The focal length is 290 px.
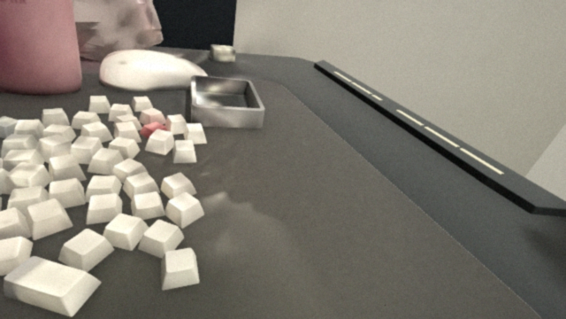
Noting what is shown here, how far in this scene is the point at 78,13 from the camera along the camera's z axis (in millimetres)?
351

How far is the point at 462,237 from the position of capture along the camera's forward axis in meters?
0.230

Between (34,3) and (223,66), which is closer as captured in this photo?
(34,3)

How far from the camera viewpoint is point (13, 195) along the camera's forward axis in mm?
170

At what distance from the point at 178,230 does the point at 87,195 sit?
0.222 feet

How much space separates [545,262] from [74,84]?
45.3cm

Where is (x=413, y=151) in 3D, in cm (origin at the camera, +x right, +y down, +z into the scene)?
(15.4, -0.9, 34.5)

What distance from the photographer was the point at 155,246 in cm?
16.1

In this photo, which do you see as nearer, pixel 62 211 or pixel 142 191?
pixel 62 211

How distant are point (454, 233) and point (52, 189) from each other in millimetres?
285

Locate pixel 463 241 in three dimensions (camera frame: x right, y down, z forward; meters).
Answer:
(0.140, 0.063, 0.226)

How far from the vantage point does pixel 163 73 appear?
1.135ft

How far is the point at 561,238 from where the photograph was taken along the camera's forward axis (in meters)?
0.252

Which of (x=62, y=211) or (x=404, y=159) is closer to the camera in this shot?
(x=62, y=211)

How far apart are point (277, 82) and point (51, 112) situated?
303 millimetres

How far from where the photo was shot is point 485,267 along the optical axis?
0.207m

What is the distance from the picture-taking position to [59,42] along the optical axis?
0.906 feet
